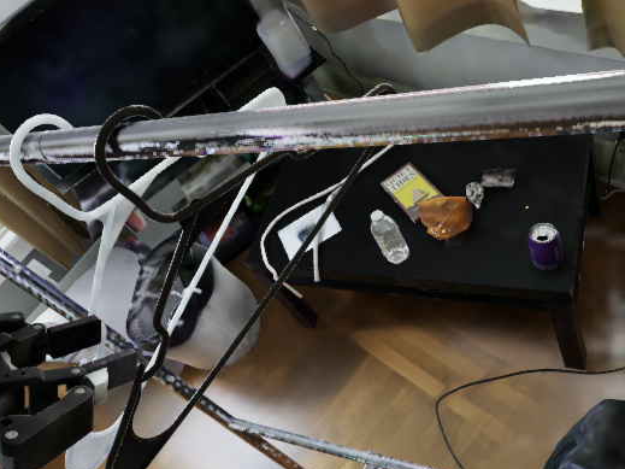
distance from the clothes rack located at (600,106) to the black coat hanger located at (119,461) - 0.42 m.
distance the white coat hanger located at (116,216) to the purple soda can located at (552,256) - 1.19 m.
the orange snack bag located at (437,217) grip opening - 0.11 m.
